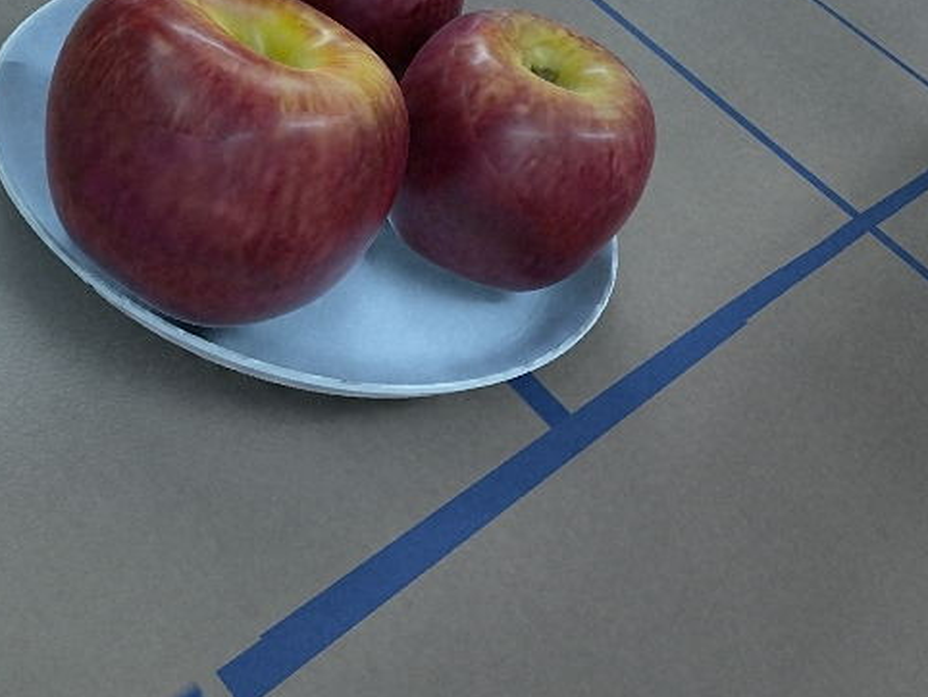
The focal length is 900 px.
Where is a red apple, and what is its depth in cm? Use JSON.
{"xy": [545, 135], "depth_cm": 23.3}
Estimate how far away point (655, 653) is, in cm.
22.2
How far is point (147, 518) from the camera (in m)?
0.194
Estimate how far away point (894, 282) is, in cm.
40.5
